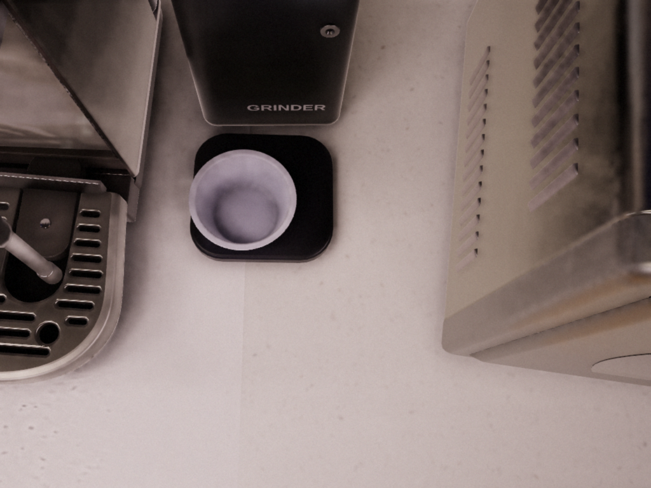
Could you check if the drip tray grid at [40, 309] is closer to the camera than 20 cm? (yes/no)
No

For this image, determine the depth of the small plastic container at [235, 189]. (in centimeters)
45.5

Say the depth of the surface at [312, 412]. (in centimeters)
42.8

